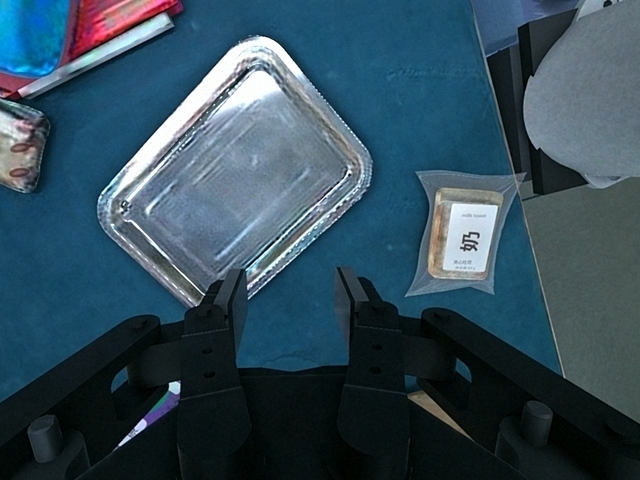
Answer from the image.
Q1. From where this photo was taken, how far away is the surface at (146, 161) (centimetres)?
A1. 35.2 centimetres

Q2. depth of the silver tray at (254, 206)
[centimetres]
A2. 38.7 centimetres

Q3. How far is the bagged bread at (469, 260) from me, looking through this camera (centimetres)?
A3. 38.1 centimetres

